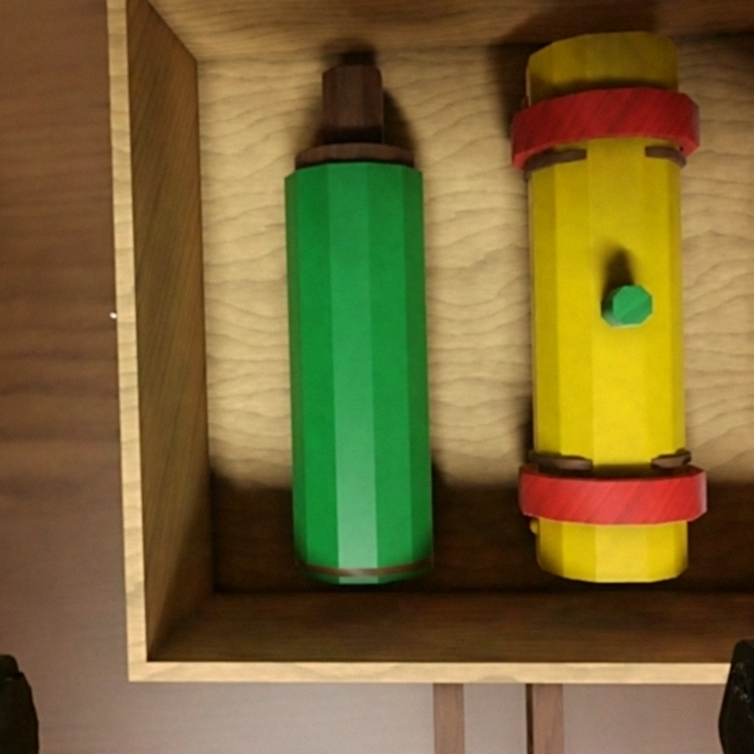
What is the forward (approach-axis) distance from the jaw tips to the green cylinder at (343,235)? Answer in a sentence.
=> The forward offset of the green cylinder at (343,235) from the gripper's fingertips along the approach axis is 16 cm.
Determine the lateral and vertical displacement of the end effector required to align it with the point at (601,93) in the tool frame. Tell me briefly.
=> You'd move 6 cm to the right and 5 cm up.
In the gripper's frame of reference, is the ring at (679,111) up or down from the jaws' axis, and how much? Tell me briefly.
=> You'd move 5 cm up.
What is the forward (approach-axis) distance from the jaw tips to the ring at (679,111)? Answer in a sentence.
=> The forward offset of the ring at (679,111) from the gripper's fingertips along the approach axis is 17 cm.
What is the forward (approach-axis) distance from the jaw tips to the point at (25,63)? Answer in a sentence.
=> The forward offset of the point at (25,63) from the gripper's fingertips along the approach axis is 24 cm.
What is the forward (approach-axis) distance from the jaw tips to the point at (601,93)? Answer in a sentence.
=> The forward offset of the point at (601,93) from the gripper's fingertips along the approach axis is 16 cm.
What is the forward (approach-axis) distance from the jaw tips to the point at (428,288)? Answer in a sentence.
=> The forward offset of the point at (428,288) from the gripper's fingertips along the approach axis is 20 cm.
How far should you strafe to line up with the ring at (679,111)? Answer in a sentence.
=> Measured left/right from the fingertips, the ring at (679,111) sits 8 cm to the right.
